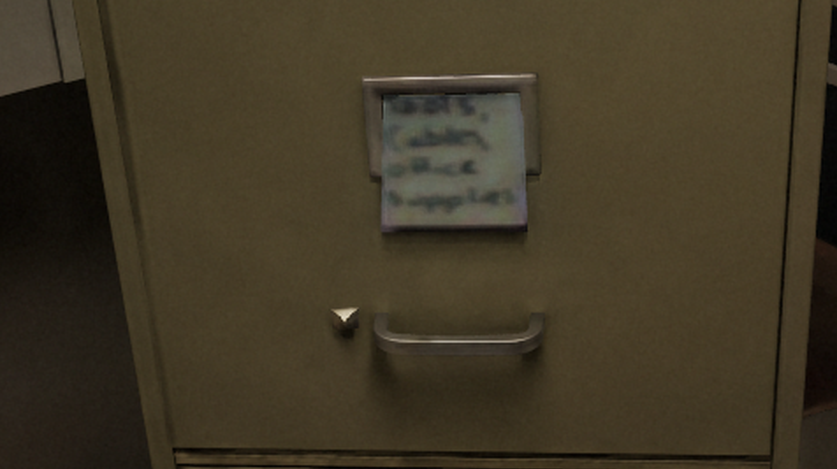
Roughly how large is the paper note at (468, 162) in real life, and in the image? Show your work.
Physical size ~ 7.4 cm
Edge pixels: (382, 162), (524, 162)
Size in the image = 524 - 382 = 142 px
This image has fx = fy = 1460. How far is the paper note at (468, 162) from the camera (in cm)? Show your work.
Distance from the camera = focal length * physical size / size in the image = 1460 * 7.4 / 142 = 76.1 cm
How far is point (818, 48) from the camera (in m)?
0.717
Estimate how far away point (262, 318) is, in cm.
82.8
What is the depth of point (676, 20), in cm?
71.8
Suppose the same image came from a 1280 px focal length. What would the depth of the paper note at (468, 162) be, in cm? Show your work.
Distance from the camera = focal length * physical size / size in the image = 1280 * 7.4 / 142 = 66.7 cm
